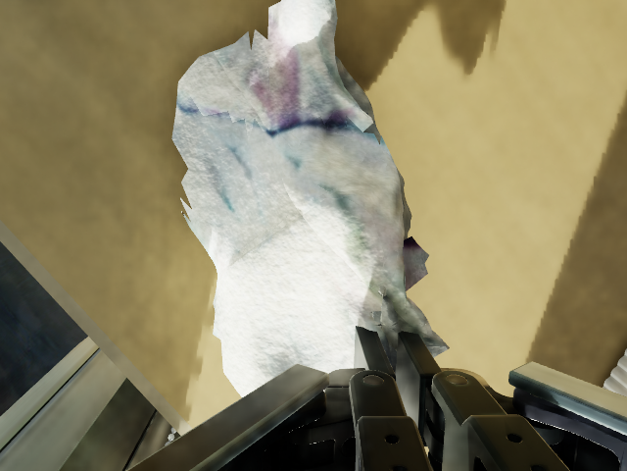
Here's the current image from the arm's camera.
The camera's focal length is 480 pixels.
**Distance of the surface at column 96, row 97 from the lens (mm)?**
219

**Determine whether the surface at column 545, row 161 is positioned at a distance of less than 100mm from the camera. Reply YES or NO.**
NO

**For this image, determine the depth of the white cloth seen at column 273, row 187. (Unit: mm)**
174

**In terms of depth, which comes first from the camera: the surface at column 361, row 20 or the surface at column 384, row 393?**
surface at column 384, row 393

**How far does the surface at column 613, row 434 lie from the point of view of this shot (mm)?**
104

